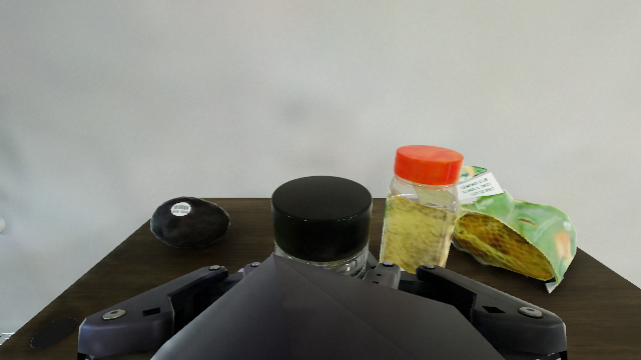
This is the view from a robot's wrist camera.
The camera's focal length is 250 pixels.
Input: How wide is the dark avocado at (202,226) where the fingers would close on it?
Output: approx. 6.2 cm
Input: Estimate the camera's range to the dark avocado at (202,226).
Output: approx. 30.4 cm
